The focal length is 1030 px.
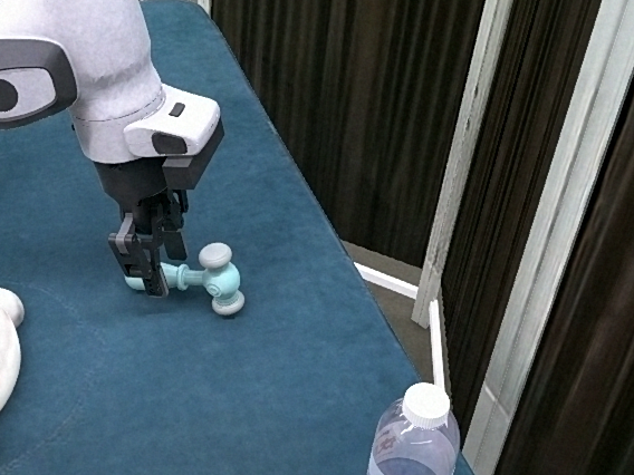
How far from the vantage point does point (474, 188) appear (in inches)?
67.79

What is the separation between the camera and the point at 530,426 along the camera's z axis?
4.659 feet

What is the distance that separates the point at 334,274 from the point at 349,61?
0.760 meters

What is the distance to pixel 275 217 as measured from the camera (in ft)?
3.853

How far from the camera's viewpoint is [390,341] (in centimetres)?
104.9

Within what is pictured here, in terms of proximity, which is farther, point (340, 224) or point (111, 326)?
point (340, 224)

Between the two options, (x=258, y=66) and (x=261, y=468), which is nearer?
(x=261, y=468)

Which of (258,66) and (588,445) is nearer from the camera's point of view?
(588,445)

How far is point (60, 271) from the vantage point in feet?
3.541

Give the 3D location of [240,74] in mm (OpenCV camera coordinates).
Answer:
(-104, -222, 1389)

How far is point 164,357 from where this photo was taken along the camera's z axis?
1.005 meters

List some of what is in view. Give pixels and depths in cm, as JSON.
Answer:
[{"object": "mint green toy hammer", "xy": [227, 274], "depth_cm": 102.1}]

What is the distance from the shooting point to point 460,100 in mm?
1737

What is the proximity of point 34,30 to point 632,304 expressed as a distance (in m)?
0.755

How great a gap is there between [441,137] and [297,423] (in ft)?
3.070

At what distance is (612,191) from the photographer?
1.146 meters

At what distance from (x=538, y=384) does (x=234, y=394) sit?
1.758 ft

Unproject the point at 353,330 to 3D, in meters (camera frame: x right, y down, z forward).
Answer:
(0.037, 0.095, 1.055)
